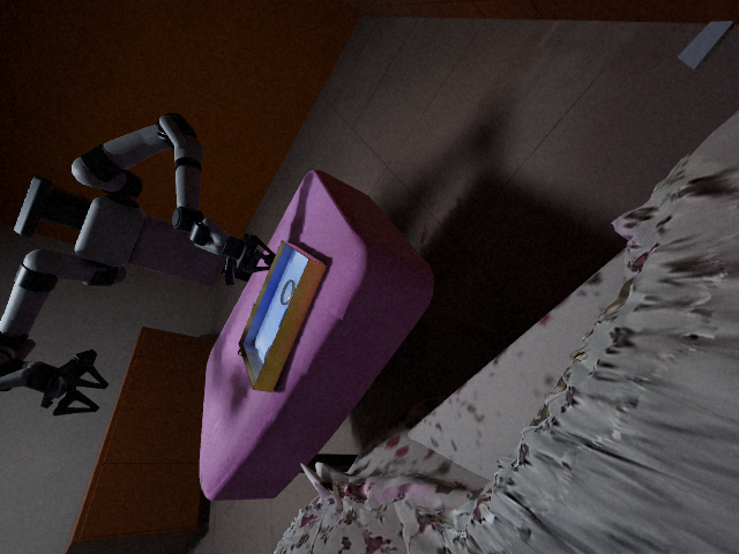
From the camera, how far is the point at (119, 192)? Answer in cm.
100.0 centimeters
I'd like to know which is nearer the camera: the shallow tray box near (266, 319) or the point at (524, 134).
The shallow tray box near (266, 319)
Report the point-to-point distance between the point at (524, 134) and the shallow tray box near (266, 319). Answer in cm.
105.0 centimeters
How far is the point at (734, 1) from me, looking through this camera? Answer in cm.
70.9 centimeters
